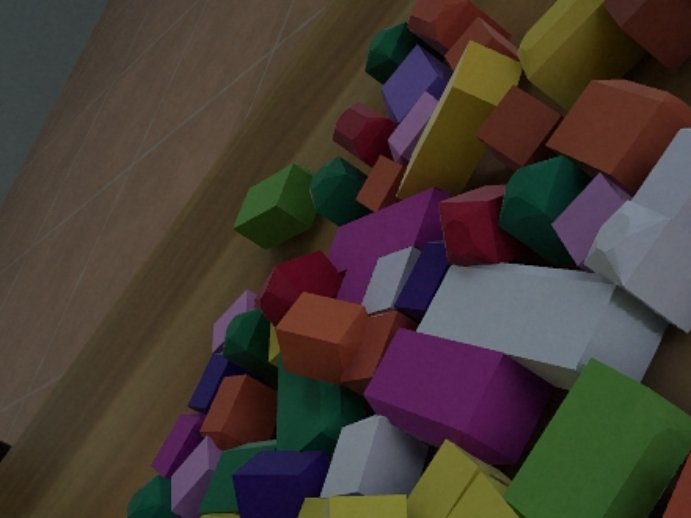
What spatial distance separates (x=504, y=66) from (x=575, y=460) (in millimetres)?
65

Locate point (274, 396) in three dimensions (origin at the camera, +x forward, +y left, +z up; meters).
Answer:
(0.179, 0.011, -0.021)

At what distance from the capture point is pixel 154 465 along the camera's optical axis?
18.9 cm

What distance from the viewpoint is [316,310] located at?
156mm

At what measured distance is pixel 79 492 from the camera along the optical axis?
0.785ft

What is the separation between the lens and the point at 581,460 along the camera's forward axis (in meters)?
0.105

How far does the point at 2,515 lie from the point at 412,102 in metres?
0.157

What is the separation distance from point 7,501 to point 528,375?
0.618 feet

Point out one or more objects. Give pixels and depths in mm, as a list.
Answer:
- loose magenta brick (497, 408): 124 mm
- loose white brick (652, 250): 111 mm
- loose green brick (606, 443): 103 mm
- loose reddish-brown brick (647, 7): 136 mm

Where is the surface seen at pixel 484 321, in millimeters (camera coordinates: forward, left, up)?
(130, -16, -7)

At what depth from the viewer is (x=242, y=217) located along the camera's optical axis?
0.715ft

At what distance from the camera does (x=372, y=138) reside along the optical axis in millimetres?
182

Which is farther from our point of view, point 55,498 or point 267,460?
point 55,498

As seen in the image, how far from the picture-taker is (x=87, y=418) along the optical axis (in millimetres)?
261

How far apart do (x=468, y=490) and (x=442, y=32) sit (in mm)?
88

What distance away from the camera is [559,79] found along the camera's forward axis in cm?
15.0

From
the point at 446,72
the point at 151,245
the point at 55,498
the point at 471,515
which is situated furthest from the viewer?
the point at 151,245

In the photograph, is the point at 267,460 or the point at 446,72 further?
the point at 446,72
